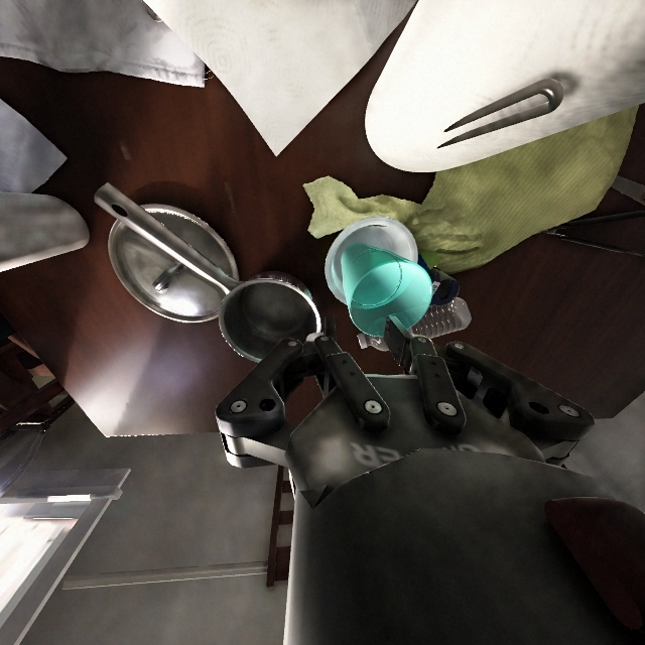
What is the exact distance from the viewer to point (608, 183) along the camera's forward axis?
11.15 inches

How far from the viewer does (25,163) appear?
0.869ft

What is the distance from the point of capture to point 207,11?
0.195 m

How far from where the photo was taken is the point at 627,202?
1.112 ft

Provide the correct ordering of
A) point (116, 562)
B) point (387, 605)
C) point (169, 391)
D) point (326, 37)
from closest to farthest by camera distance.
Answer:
1. point (387, 605)
2. point (326, 37)
3. point (169, 391)
4. point (116, 562)

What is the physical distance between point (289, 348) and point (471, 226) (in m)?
0.325

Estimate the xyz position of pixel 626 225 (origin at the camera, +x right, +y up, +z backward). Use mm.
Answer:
(515, 165, -358)

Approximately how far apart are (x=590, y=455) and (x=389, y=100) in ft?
3.900

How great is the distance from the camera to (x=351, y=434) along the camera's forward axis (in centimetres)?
7.0

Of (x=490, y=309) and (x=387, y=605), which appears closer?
(x=387, y=605)

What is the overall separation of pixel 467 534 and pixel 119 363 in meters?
0.608

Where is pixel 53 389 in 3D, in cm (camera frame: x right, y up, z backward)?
(-58.4, -14.6, -45.9)

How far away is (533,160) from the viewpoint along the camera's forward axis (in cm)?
25.6

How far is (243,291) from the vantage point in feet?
1.203

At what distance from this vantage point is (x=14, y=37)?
0.719 feet

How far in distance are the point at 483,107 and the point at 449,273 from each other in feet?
0.923

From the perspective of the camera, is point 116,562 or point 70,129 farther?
point 116,562
